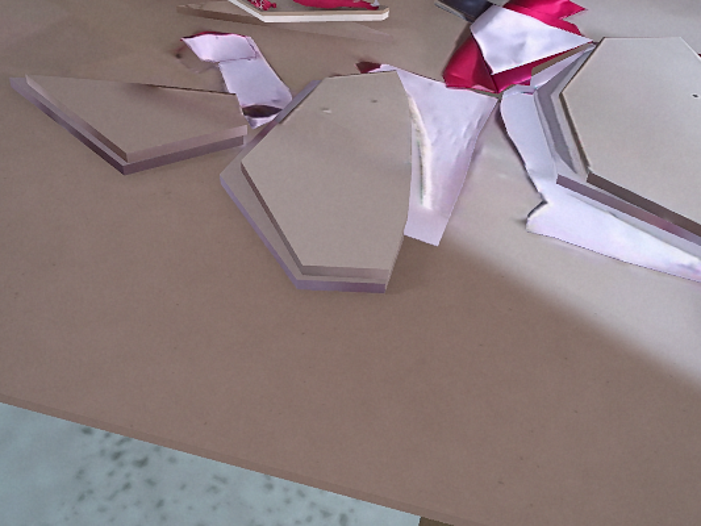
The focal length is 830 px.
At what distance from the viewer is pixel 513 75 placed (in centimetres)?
128.3

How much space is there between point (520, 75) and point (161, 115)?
55.3cm

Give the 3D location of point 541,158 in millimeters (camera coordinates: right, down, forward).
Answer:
(267, -146, 1151)

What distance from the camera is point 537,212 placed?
106.7 centimetres

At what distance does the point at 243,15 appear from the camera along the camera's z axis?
135.6 centimetres

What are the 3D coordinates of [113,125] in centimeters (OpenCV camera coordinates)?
(-31.0, -18.0, 109.4)

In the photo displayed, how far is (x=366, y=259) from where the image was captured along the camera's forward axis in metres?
0.941

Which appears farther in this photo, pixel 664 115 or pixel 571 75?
pixel 571 75

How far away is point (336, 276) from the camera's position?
941 mm

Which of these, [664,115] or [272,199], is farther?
[664,115]

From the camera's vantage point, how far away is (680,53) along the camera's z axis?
4.333 feet

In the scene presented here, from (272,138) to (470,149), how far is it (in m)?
0.277

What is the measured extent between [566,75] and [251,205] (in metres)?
0.572

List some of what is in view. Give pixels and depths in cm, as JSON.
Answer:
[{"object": "curled strip", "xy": [249, 87], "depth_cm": 122.9}, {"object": "pale fabric", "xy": [606, 228], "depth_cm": 105.3}, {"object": "beige polygonal cutout", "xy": [326, 193], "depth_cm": 101.9}]

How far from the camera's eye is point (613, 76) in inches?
49.40

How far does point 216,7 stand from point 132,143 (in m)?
0.408

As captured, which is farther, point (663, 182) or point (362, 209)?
point (663, 182)

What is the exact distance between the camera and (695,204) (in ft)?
3.430
